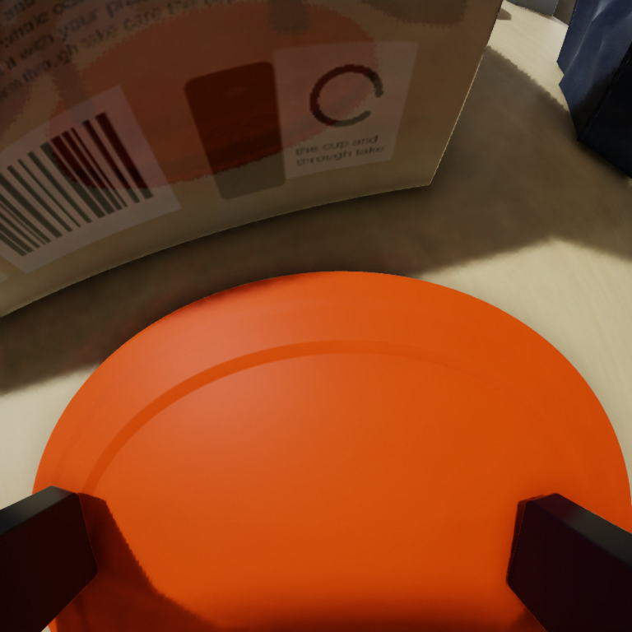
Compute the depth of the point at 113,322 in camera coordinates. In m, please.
0.075

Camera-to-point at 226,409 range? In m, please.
0.058

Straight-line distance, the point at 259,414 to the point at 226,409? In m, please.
0.006

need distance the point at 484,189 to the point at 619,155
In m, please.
0.103

